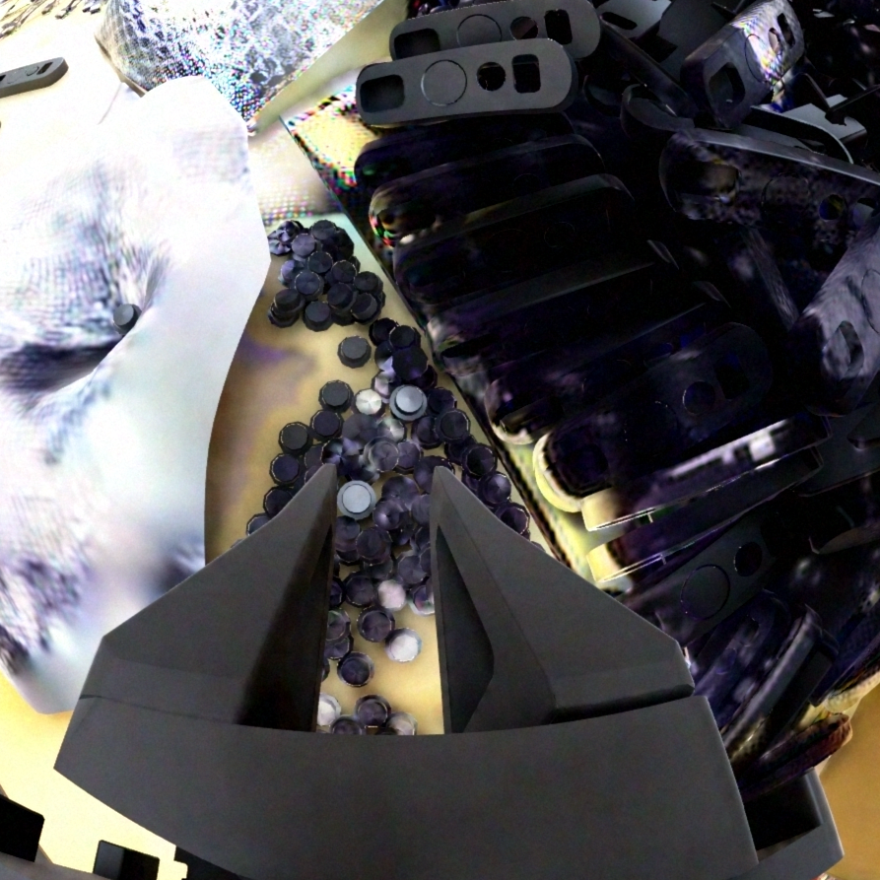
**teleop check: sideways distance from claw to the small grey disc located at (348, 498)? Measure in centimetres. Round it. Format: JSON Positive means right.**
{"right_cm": -1}

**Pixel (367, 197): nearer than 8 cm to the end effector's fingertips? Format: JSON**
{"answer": false}

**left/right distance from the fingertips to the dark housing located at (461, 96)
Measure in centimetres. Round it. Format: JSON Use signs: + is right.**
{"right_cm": 3}

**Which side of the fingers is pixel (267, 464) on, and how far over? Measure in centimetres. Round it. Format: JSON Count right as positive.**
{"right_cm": -4}

